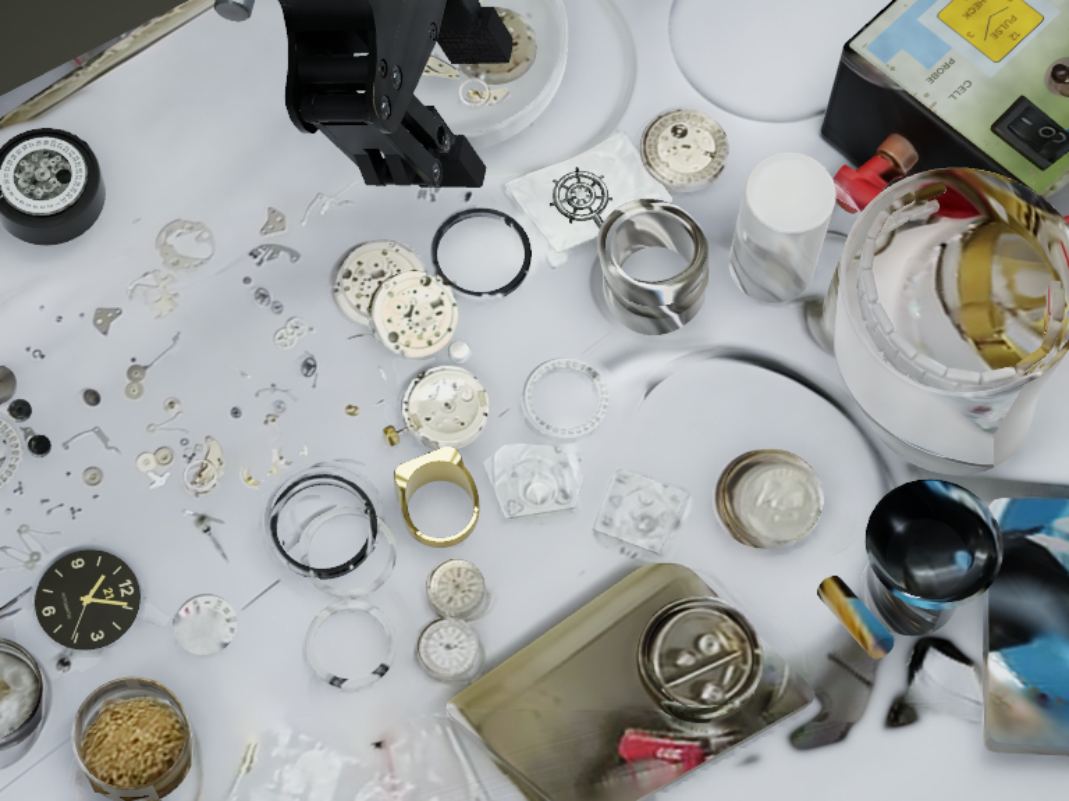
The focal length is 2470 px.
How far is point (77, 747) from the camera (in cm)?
66.6
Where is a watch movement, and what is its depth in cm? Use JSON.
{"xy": [53, 202], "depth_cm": 72.9}
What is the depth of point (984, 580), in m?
0.665
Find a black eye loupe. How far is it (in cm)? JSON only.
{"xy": [915, 568], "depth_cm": 67.7}
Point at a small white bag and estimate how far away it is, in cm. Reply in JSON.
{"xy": [585, 198], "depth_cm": 74.7}
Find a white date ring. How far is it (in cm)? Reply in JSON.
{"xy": [535, 417], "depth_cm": 71.9}
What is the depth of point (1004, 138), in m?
0.702
